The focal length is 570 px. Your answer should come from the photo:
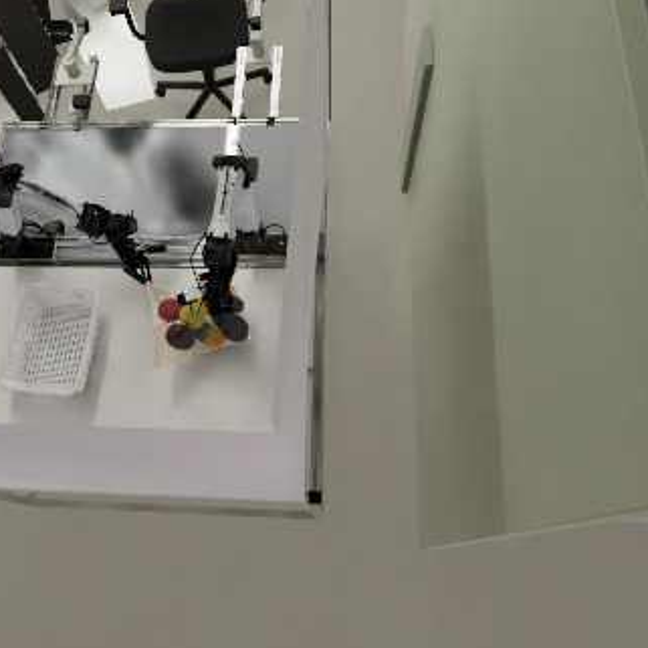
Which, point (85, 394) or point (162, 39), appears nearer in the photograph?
point (85, 394)

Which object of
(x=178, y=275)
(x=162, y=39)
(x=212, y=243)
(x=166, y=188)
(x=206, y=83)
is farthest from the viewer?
(x=206, y=83)

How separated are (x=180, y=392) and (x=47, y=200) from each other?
65.8cm

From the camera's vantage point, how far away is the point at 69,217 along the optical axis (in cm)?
157.2

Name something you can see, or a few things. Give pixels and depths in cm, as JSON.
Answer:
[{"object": "white plastic basket", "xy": [15, 384], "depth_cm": 163.7}]

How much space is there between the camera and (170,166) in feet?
6.627

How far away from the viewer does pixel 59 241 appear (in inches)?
74.35

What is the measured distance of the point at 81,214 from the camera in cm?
158.6

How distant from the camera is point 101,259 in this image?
1863 mm

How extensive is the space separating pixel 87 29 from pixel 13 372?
1.338 meters

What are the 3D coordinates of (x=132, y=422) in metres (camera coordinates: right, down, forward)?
(-0.584, 0.298, 1.645)

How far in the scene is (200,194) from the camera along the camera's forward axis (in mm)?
1970

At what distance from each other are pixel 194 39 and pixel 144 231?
1.213 metres

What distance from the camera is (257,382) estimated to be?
169.5 cm

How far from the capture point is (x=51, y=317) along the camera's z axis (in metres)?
1.775

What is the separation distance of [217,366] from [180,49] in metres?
1.671

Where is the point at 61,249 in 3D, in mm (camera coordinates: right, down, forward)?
(-898, -254, 1876)

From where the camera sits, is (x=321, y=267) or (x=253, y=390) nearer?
(x=253, y=390)
